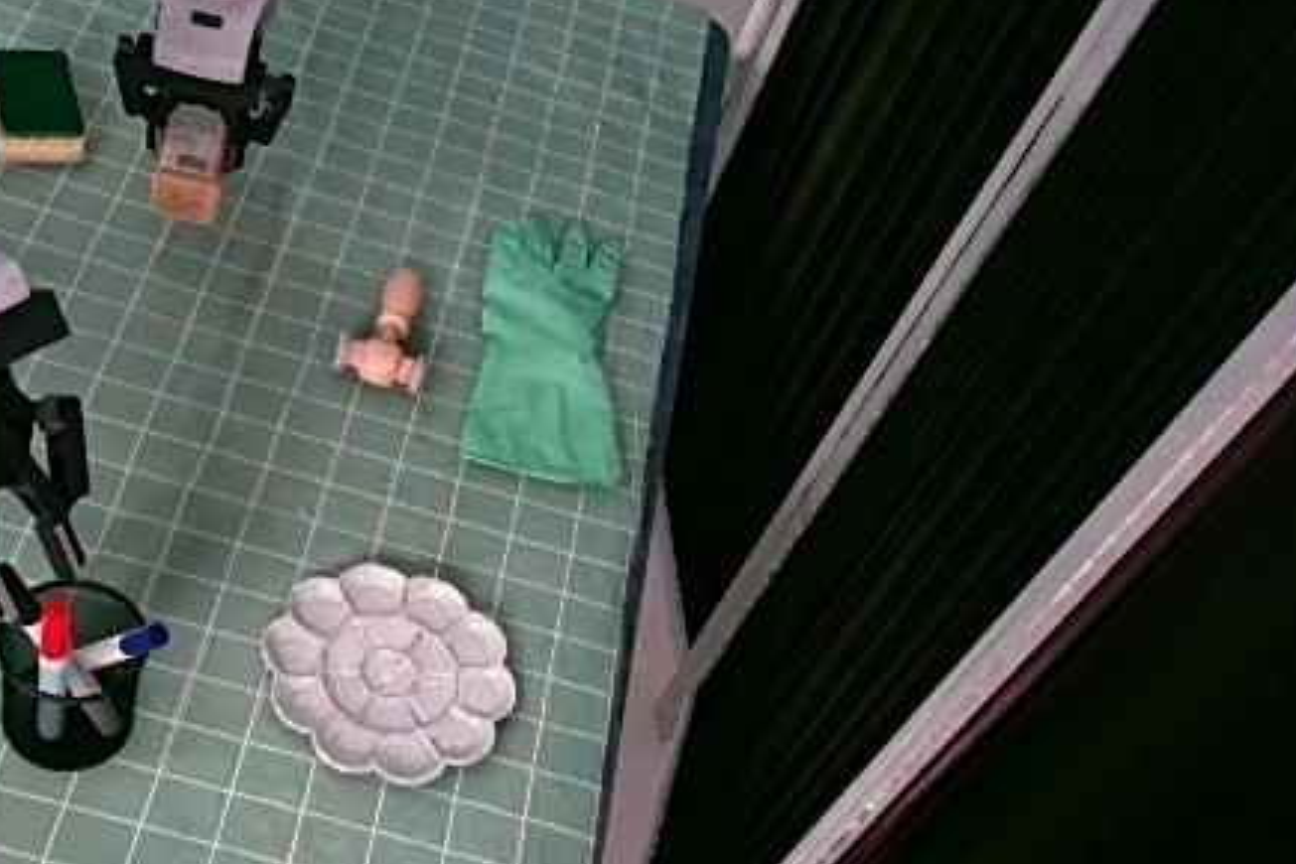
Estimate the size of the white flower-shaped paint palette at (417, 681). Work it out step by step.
Real size ≈ 17.9 cm
Endpoints: (262, 643), (511, 705)
Size in the image = √((511 − 262)² + (705 − 643)²) = 257 px
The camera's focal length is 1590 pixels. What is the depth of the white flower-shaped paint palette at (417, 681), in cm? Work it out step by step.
Depth = focal length × real size / size in the image = 1590 × 17.9 / 257 = 110.7 cm
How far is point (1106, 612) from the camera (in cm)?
80.6
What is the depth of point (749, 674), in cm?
164.6
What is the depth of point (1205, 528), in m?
0.74
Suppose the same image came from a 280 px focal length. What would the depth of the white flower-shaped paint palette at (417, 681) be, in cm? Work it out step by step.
Depth = focal length × real size / size in the image = 280 × 17.9 / 257 = 19.5 cm
